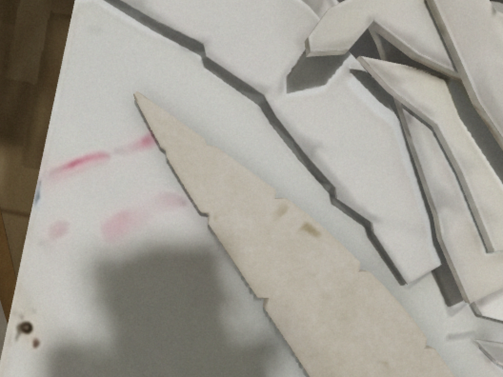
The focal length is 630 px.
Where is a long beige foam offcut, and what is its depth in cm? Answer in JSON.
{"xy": [308, 298], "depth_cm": 31.7}
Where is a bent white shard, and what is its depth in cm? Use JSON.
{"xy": [398, 11], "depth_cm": 26.7}
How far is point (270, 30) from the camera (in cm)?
30.0
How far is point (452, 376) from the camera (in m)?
0.32
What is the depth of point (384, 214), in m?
0.31
